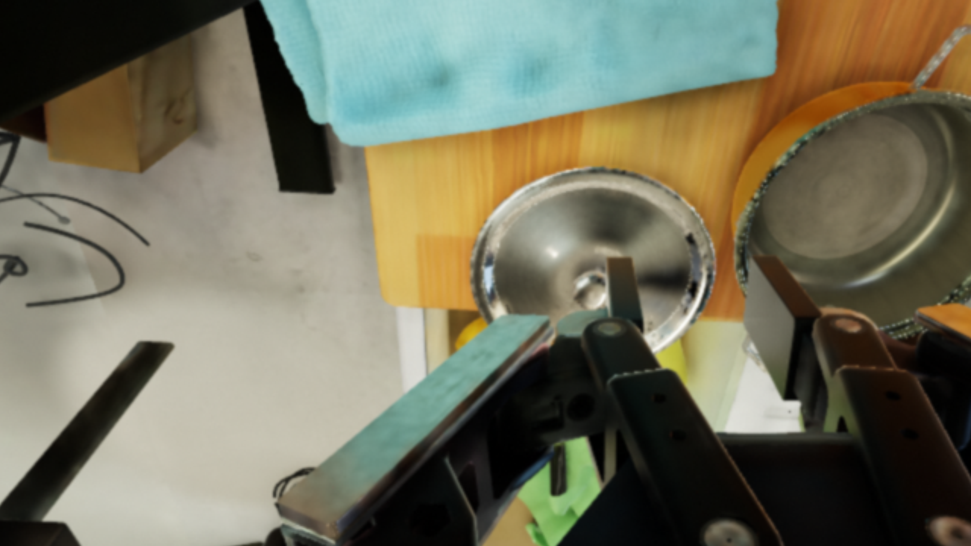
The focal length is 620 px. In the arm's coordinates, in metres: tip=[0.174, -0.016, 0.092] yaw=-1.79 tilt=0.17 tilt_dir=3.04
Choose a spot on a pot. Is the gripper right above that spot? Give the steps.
Pot: pixel (891, 219)
Spot straight below the gripper: (653, 175)
Offset right in the picture: about 0.093 m
Offset up in the picture: about -0.021 m
Picture right, in the arm's axes = (cos(yaw), sin(yaw)) = (cos(-1.79), sin(-1.79)) = (-0.217, -0.976)
Picture up, in the arm's axes = (-sin(yaw), cos(yaw)) = (0.976, -0.217)
Move = offset right * picture right + offset up * picture up = 0.093 * (-0.217, -0.976) + (-0.021) * (0.976, -0.217) = (-0.041, -0.086) m
Goal = tip + move = (0.174, -0.016) + (-0.041, -0.086) = (0.133, -0.102) m
Length of the move = sqrt((-0.041)^2 + (-0.086)^2) = 0.095 m
Lined up (within 0.02 m)? 0.095 >= 0.02, so no
